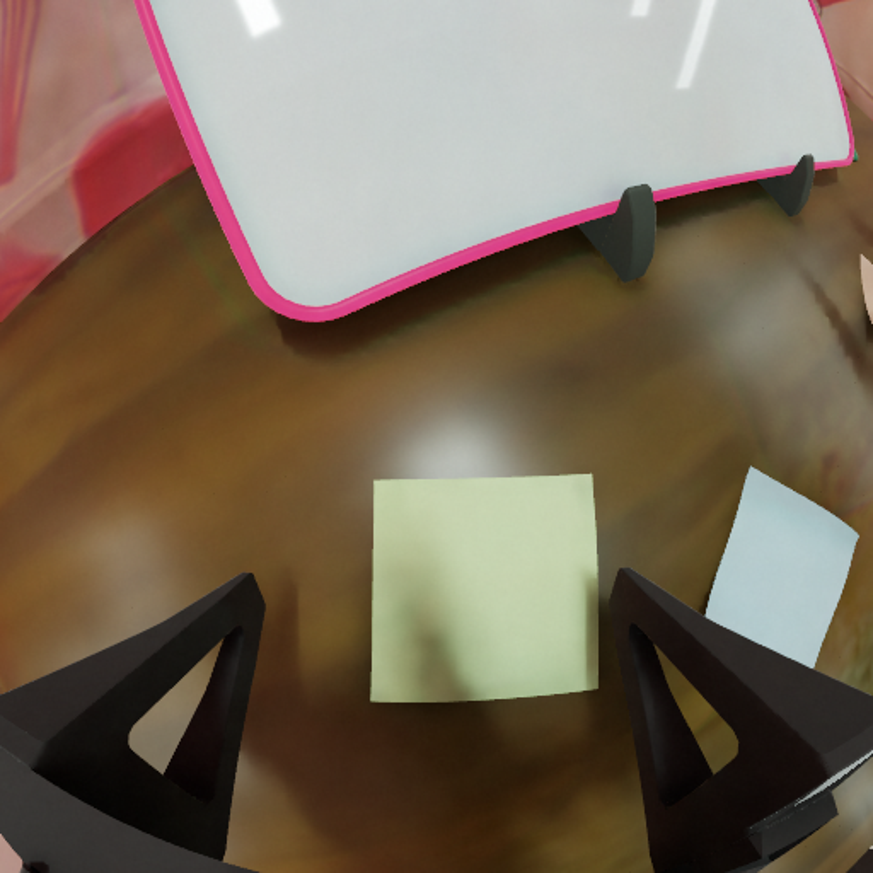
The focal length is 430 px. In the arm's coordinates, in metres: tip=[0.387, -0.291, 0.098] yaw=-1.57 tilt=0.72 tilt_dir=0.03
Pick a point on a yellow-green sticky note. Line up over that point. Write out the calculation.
Yellow-green sticky note: pixel (495, 587)
Spot straight below the gripper: (440, 585)
Offset right in the picture ≈ 0.018 m
Offset up in the picture ≈ -0.001 m
Picture right, in the arm's axes = (cos(yaw), sin(yaw)) = (cos(-1.57), sin(-1.57)) = (0.001, -1.000)
Picture up, in the arm's axes = (-sin(yaw), cos(yaw)) = (1.000, 0.001)
Move = offset right × picture right + offset up × picture up = 0.018 × (0.001, -1.000) + (-0.001) × (1.000, 0.001) = (-0.001, -0.018) m
Goal = tip + move = (0.387, -0.291) + (-0.001, -0.018) = (0.386, -0.309) m
Distance to move = √((-0.001)² + (-0.018)²) = 0.018 m
Lined up before the move (within 0.02 m)? 0.018 < 0.02, so yes
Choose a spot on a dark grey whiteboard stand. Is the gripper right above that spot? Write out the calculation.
Dark grey whiteboard stand: pixel (636, 210)
Spot straight below the gripper: (440, 585)
Offset right in the picture ≈ 0.077 m
Offset up in the picture ≈ 0.126 m
Picture right, in the arm's axes = (cos(yaw), sin(yaw)) = (cos(-1.57), sin(-1.57)) = (0.001, -1.000)
Picture up, in the arm's axes = (-sin(yaw), cos(yaw)) = (1.000, 0.001)
Move = offset right × picture right + offset up × picture up = 0.077 × (0.001, -1.000) + 0.126 × (1.000, 0.001) = (0.126, -0.077) m
Goal = tip + move = (0.387, -0.291) + (0.126, -0.077) = (0.513, -0.368) m
Distance to move = √(0.126² + (-0.077)²) = 0.148 m
Lined up (within 0.02 m)? 0.148 ≥ 0.02, so no
